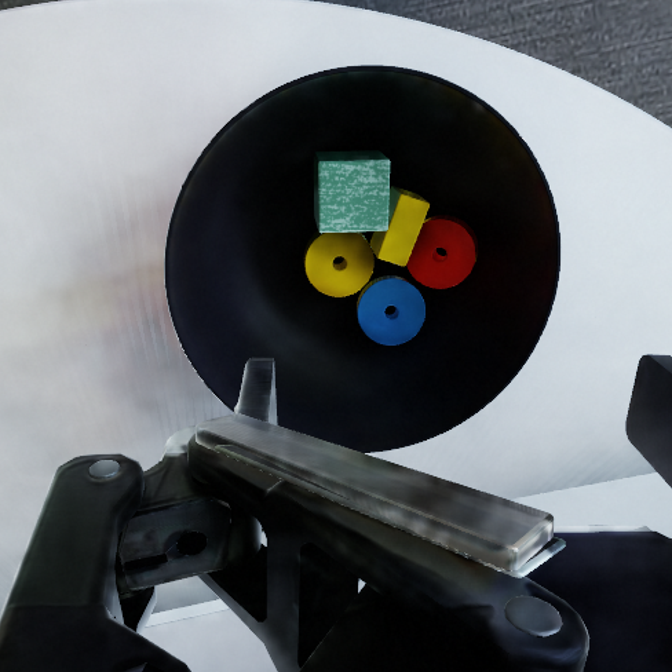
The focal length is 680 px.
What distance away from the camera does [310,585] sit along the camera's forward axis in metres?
0.096

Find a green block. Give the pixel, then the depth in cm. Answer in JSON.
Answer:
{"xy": [366, 187], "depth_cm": 31.4}

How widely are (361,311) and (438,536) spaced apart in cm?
28.0

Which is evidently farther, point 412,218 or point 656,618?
point 412,218

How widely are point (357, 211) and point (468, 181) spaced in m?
0.060

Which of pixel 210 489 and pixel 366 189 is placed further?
pixel 366 189

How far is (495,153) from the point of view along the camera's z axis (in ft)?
1.022

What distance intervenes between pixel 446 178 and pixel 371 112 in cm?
5.1

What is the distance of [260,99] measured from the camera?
0.269 meters

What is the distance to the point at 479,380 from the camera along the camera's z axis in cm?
33.6

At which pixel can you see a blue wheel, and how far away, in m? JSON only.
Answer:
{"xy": [402, 331], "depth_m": 0.356}

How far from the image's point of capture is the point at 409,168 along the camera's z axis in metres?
0.346

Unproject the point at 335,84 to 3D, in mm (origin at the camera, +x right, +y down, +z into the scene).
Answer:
(-1, -106, 292)

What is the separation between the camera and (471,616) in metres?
0.073

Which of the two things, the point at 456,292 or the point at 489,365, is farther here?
the point at 456,292

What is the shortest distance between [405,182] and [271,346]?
108 millimetres

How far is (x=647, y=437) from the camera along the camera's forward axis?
15.8 centimetres

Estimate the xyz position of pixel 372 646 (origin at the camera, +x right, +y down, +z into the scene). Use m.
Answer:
(0.004, 0.035, 0.077)

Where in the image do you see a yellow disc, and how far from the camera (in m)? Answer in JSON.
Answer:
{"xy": [342, 282], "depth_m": 0.349}

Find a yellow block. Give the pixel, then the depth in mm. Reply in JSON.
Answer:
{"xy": [397, 243], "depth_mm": 329}

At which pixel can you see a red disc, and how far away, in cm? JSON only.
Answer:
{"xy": [457, 230], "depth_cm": 33.7}

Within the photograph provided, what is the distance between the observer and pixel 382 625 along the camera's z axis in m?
0.081
